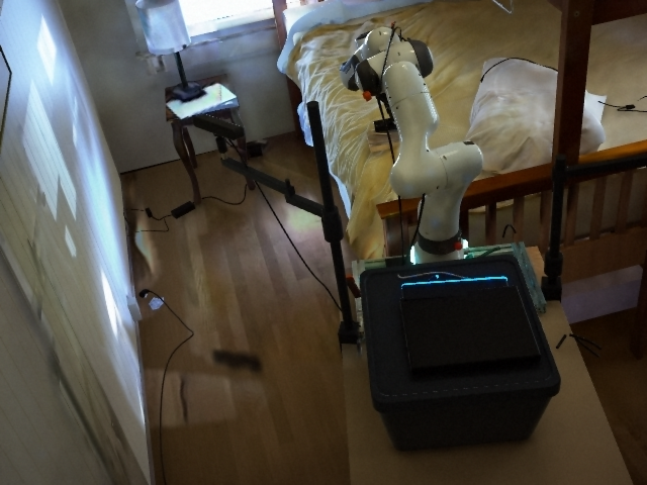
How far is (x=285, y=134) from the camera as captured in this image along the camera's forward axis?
455.6cm

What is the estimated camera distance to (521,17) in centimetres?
353.4

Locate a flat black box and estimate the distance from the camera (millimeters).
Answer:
(478, 324), 1702 millimeters

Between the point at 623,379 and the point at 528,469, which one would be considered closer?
the point at 528,469

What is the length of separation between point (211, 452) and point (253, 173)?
1.285 metres

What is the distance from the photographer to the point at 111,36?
399.0cm

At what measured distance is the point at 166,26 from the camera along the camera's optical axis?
367.8 cm

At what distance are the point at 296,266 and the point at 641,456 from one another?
1685 millimetres

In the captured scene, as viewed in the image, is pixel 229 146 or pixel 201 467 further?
pixel 229 146

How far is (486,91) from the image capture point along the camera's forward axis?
270.6cm

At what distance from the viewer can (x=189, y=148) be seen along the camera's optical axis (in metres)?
4.290

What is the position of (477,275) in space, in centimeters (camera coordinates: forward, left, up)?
(186.8, -37.5, -8.0)

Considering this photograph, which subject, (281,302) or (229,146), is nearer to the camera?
(281,302)

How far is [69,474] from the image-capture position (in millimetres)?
1754

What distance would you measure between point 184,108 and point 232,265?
856 mm

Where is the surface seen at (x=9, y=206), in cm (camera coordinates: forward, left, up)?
(187.1, 76.6, 8.8)

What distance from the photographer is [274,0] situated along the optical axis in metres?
3.996

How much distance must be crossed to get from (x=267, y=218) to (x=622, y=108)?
1.815 m

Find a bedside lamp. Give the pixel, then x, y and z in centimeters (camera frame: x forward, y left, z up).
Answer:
(162, 25), at (367.0, 77.2, 103.8)

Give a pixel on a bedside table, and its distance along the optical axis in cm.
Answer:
(212, 97), 393.3 cm
